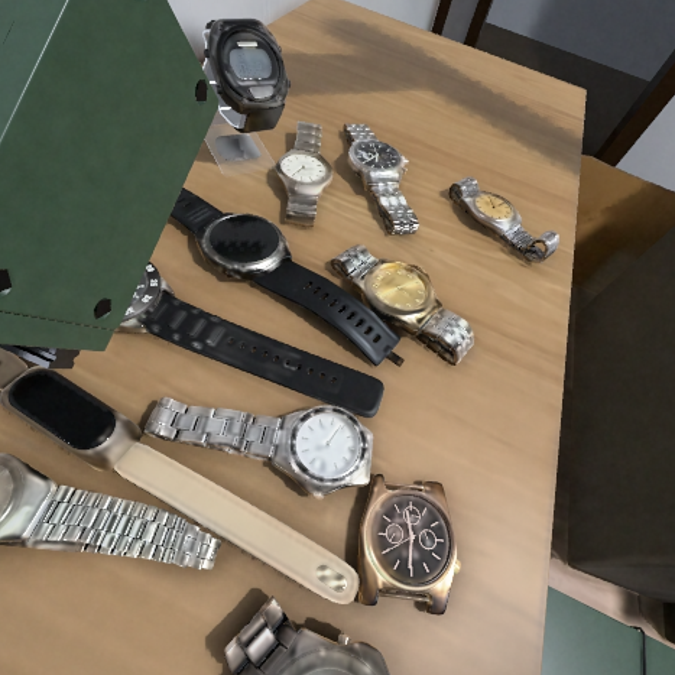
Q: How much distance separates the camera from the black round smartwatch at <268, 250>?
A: Around 8.5 inches
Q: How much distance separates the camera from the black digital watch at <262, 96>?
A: Around 8.7 inches
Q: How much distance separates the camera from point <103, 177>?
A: Around 2.9 inches
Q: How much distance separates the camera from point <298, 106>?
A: Around 13.1 inches
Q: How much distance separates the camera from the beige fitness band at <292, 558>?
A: Around 5.5 inches
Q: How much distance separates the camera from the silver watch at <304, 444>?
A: Around 6.3 inches
